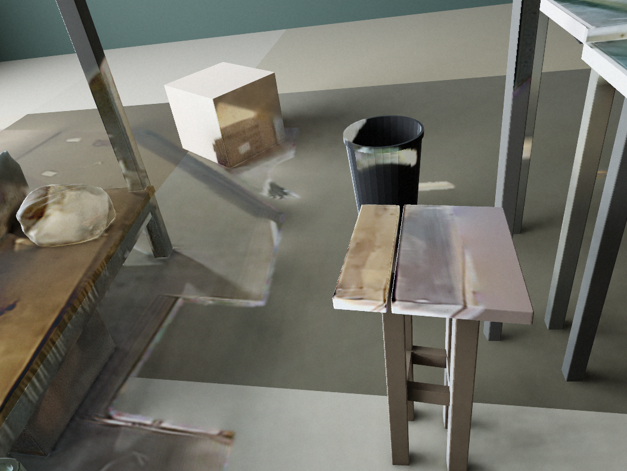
please estimate depth for the spot at x=210, y=351
Answer in a sentence. The picture puts the spot at x=210, y=351 at a depth of 1.56 m.
please estimate depth for the wooden stool seen at x=457, y=256
Answer in a sentence. The picture puts the wooden stool seen at x=457, y=256 at a depth of 0.88 m.
please estimate depth for the spot at x=551, y=165
Answer in a sentence. The picture puts the spot at x=551, y=165 at a depth of 2.21 m.
please estimate depth for the spot at x=142, y=375
Answer in a sentence. The picture puts the spot at x=142, y=375 at a depth of 1.51 m.
